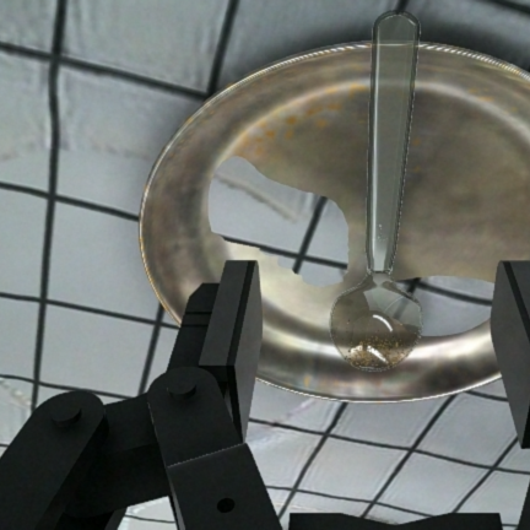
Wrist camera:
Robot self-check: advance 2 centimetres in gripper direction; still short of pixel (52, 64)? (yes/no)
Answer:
yes
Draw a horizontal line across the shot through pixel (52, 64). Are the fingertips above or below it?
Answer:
below
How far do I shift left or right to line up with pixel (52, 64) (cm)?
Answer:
7.9 left
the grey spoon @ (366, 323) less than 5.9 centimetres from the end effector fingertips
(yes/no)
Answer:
no
